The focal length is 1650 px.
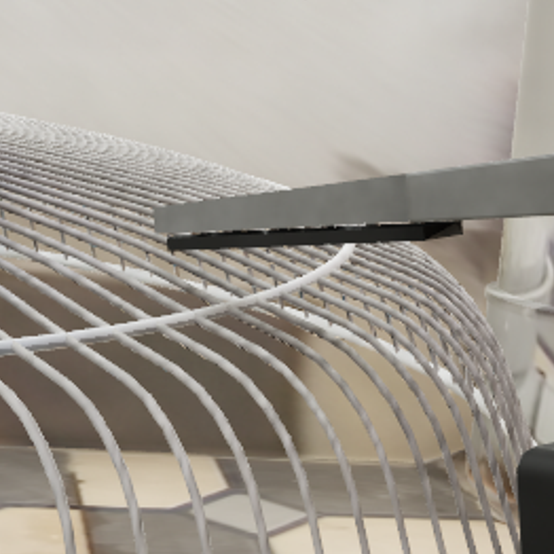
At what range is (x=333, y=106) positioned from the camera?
0.84 metres

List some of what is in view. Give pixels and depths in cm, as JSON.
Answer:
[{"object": "white wire fan cage", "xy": [51, 153], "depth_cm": 34.0}]

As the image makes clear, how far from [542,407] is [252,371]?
0.490 ft

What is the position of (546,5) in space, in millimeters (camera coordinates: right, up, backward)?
(125, 126, -773)

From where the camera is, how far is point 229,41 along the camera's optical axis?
0.82m

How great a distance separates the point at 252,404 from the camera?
84.1 centimetres

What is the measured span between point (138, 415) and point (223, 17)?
8.00 inches

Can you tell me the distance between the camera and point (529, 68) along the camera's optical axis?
0.79 metres

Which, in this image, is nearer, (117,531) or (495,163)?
(495,163)

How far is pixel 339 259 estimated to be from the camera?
31.1 centimetres

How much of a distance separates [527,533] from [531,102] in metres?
0.62

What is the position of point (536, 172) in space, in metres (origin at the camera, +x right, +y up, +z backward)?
(0.033, 0.013, -0.214)

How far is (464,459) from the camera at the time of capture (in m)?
0.84

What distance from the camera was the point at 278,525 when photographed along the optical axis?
742 mm

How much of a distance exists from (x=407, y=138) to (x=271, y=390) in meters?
0.15

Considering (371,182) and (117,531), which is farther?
(117,531)

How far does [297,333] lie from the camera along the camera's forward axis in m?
0.84
